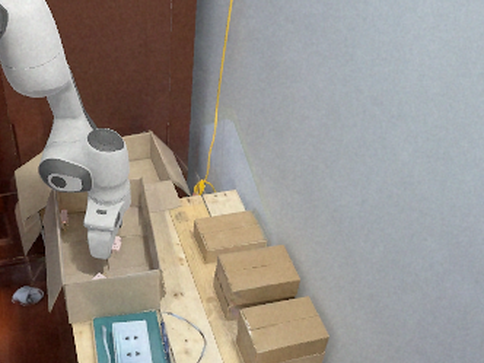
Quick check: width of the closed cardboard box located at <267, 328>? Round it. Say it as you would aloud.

Fifteen centimetres.

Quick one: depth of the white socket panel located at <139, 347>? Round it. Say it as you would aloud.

One hundred twenty-four centimetres.

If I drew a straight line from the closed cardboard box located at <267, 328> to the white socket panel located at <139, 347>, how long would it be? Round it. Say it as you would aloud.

Twenty-five centimetres.

